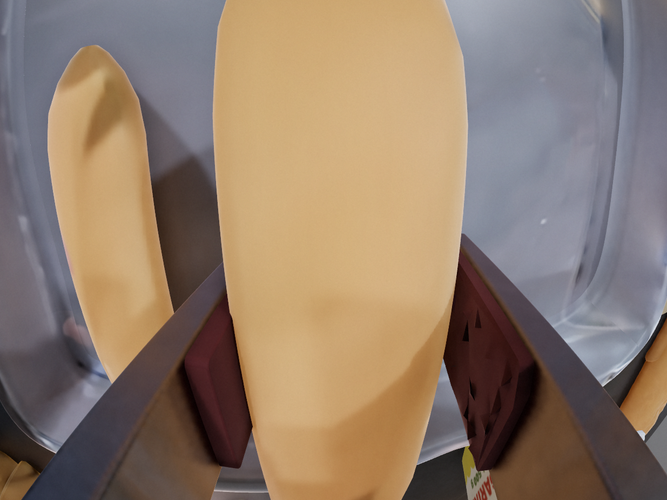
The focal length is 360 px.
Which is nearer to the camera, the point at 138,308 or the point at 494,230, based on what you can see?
the point at 138,308

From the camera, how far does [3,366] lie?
94 mm

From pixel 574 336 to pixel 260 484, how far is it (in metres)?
0.184

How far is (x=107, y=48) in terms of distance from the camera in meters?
0.102

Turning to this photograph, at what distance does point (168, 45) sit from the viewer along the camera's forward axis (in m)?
0.107

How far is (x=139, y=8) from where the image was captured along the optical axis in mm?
99

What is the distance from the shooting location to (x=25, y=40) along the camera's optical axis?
0.091 meters

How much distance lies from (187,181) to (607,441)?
138 mm

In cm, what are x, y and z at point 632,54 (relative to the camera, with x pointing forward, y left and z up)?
(12.8, -16.5, 10.8)

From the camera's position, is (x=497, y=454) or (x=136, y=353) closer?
(x=497, y=454)

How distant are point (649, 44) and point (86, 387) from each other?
345 millimetres

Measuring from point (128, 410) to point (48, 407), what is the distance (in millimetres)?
150

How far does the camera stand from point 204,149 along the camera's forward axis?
123mm

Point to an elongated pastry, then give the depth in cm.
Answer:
(383, 173), 3.6 cm

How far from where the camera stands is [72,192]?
0.077 meters

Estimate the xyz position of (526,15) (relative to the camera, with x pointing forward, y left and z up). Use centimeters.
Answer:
(11.9, -8.5, 10.4)

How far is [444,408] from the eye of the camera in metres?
0.145

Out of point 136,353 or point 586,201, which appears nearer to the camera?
point 136,353
